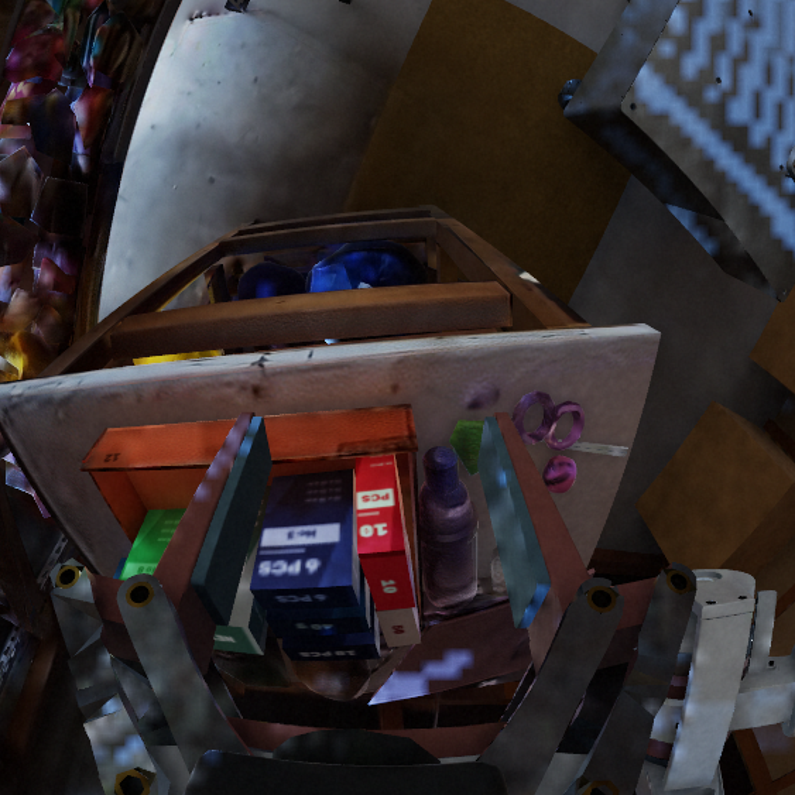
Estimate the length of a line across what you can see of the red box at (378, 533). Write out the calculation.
Physical size ≈ 2.2 cm
Edges: (357, 536), (405, 530)
Size in the image = √((405 - 357)² + (536 - 530)²) = 48 px
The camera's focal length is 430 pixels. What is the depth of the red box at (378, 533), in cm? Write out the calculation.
Distance = focal length × physical size / size in the image = 430 × 2.2 / 48 = 19.7 cm
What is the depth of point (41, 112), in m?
0.38
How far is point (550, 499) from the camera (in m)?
0.09
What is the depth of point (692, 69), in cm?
41.2
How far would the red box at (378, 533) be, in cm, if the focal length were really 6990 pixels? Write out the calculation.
Distance = focal length × physical size / size in the image = 6990 × 2.2 / 48 = 320.4 cm
